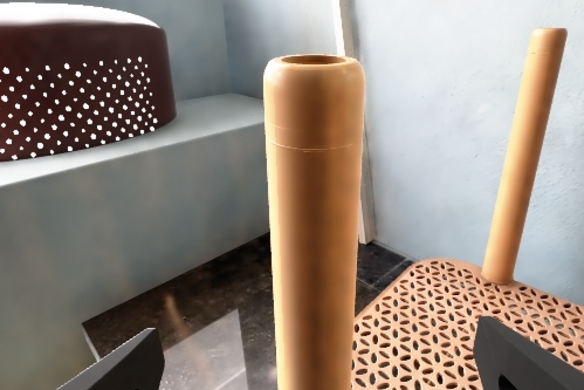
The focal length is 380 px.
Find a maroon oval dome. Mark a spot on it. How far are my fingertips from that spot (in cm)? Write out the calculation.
Where the fingertips would meet: at (317, 338), depth: about 10.8 cm
Maroon oval dome: at (95, 76), depth: about 65.3 cm
Forward = object depth - fingertip depth = 65.3 - 10.8 = 54.5 cm
Right of the fingertips: about -37.9 cm
Down from the fingertips: about -21.8 cm
Distance = sqrt(forward^2 + right^2 + down^2) = sqrt(54.5^2 + (-37.9)^2 + (-21.8)^2) = 69.9 cm
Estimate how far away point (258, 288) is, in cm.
74.4
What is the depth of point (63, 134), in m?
0.642
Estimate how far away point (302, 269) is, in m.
0.149
